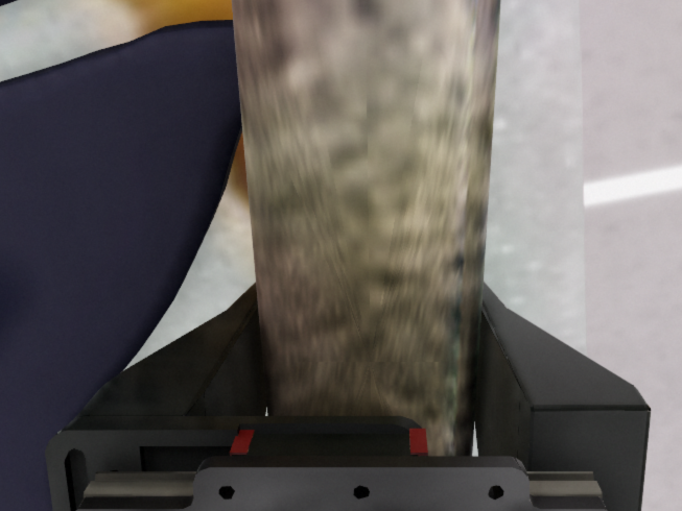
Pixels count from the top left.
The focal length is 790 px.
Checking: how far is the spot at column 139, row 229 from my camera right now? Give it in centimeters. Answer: 23.3 cm
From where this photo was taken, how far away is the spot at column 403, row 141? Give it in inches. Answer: 6.1 in
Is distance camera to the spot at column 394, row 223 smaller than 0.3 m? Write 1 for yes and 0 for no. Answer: 1
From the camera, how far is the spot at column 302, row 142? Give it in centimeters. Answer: 15.6 cm
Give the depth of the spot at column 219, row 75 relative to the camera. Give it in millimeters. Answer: 212 mm
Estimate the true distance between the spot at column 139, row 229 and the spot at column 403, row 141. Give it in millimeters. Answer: 107 mm
